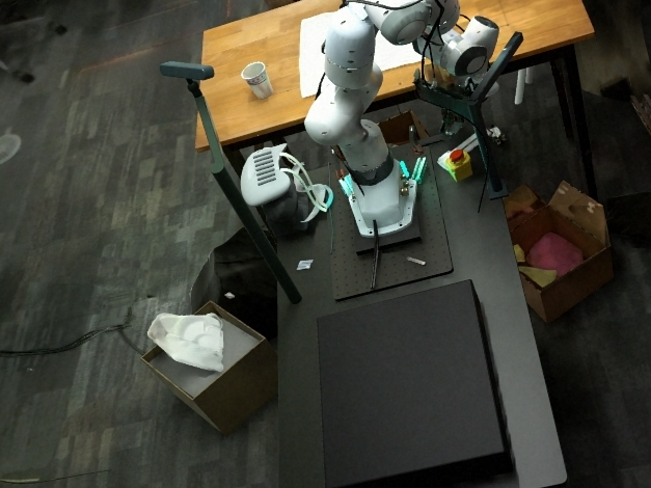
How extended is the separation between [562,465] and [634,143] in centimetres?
182.1

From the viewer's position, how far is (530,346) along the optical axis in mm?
2096

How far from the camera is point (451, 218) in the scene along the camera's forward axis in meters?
2.416

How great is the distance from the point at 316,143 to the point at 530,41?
149.2 centimetres

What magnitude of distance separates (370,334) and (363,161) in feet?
1.492

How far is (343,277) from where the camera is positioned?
2.394 metres

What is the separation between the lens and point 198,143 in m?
2.829

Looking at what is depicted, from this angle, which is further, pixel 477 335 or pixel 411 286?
pixel 411 286

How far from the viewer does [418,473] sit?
1905mm

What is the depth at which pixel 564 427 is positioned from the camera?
2783 mm

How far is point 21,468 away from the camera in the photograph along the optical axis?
133.19 inches

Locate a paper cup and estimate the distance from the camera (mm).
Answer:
(254,72), 2853 mm

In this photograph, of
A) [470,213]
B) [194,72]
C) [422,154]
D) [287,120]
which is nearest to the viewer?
[194,72]

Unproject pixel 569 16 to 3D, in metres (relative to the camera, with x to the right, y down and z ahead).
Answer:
(0.691, -0.646, 2.639)

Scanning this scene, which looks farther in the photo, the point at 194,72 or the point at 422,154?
the point at 422,154

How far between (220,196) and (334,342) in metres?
1.898

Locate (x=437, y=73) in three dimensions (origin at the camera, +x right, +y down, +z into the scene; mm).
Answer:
(294, -447, 2450)

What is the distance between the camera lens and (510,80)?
12.568ft

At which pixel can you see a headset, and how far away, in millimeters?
(272,181), 2446 millimeters
